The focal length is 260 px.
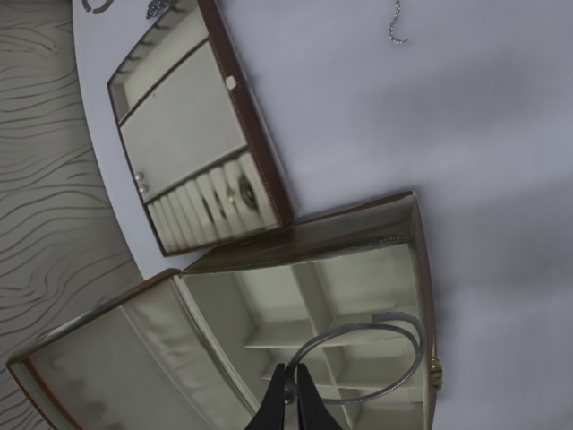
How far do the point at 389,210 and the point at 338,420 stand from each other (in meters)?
0.250

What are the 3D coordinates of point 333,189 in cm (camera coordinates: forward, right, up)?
(18.6, 3.4, 1.8)

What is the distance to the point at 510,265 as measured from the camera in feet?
0.459

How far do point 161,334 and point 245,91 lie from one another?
0.689 ft

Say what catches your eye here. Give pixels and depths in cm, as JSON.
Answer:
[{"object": "brown jewelry tray", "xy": [190, 84], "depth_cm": 17.9}, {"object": "silver bangle", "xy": [291, 365], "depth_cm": 10.2}]

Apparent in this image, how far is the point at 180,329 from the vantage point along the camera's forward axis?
0.206 m

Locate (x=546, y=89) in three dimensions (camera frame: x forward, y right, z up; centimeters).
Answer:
(9.4, 16.5, 8.0)

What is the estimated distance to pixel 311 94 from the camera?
0.169m

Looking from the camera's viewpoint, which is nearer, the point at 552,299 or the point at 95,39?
the point at 552,299

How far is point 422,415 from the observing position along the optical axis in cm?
19.0

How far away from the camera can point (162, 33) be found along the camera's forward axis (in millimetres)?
195

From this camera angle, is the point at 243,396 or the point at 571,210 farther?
the point at 243,396

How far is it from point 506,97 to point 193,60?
0.221 meters

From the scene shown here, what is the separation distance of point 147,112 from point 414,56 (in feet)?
0.741

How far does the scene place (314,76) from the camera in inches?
6.44

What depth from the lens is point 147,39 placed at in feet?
0.630

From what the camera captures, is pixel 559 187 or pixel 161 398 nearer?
pixel 559 187

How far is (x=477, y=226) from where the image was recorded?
0.146 meters
